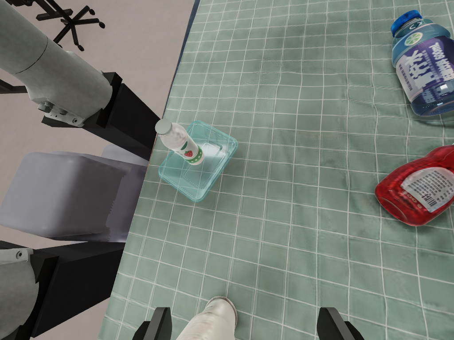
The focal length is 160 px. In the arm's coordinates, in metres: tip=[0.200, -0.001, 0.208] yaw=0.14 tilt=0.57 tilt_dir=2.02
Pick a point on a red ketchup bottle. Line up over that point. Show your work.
Red ketchup bottle: pixel (430, 192)
Going straight down, the gripper lands at: (254, 246)
Offset right in the image ≈ 0.257 m
Offset up in the image ≈ 0.086 m
Image right, in the arm's axes = (cos(yaw), sin(yaw)) = (cos(0.14), sin(0.14)) = (0.990, 0.140)
Image up, in the arm's axes = (-sin(yaw), cos(yaw)) = (-0.140, 0.990)
Move = offset right × image right + offset up × image up = 0.257 × (0.990, 0.140) + 0.086 × (-0.140, 0.990) = (0.242, 0.121) m
Goal = tip + move = (0.200, -0.001) + (0.242, 0.121) = (0.442, 0.120) m
Distance to move = √(0.242² + 0.121²) = 0.271 m
Already lined up (within 0.02 m)? 0.271 ≥ 0.02, so no
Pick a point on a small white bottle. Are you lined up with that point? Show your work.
Small white bottle: pixel (183, 146)
Going straight down, the gripper lands at: (254, 246)
Offset right in the image ≈ -0.090 m
Offset up in the image ≈ 0.150 m
Image right, in the arm's axes = (cos(yaw), sin(yaw)) = (cos(0.14), sin(0.14)) = (0.990, 0.140)
Image up, in the arm's axes = (-sin(yaw), cos(yaw)) = (-0.140, 0.990)
Move = offset right × image right + offset up × image up = -0.090 × (0.990, 0.140) + 0.150 × (-0.140, 0.990) = (-0.110, 0.136) m
Goal = tip + move = (0.200, -0.001) + (-0.110, 0.136) = (0.090, 0.135) m
Distance to move = √((-0.110)² + 0.136²) = 0.175 m
Lined up (within 0.02 m)? 0.175 ≥ 0.02, so no
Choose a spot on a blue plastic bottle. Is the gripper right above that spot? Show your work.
Blue plastic bottle: pixel (429, 75)
Going straight down, the gripper lands at: (254, 246)
Offset right in the image ≈ 0.300 m
Offset up in the image ≈ 0.277 m
Image right, in the arm's axes = (cos(yaw), sin(yaw)) = (cos(0.14), sin(0.14)) = (0.990, 0.140)
Image up, in the arm's axes = (-sin(yaw), cos(yaw)) = (-0.140, 0.990)
Move = offset right × image right + offset up × image up = 0.300 × (0.990, 0.140) + 0.277 × (-0.140, 0.990) = (0.258, 0.316) m
Goal = tip + move = (0.200, -0.001) + (0.258, 0.316) = (0.458, 0.315) m
Distance to move = √(0.258² + 0.316²) = 0.408 m
Lined up (within 0.02 m)? 0.408 ≥ 0.02, so no
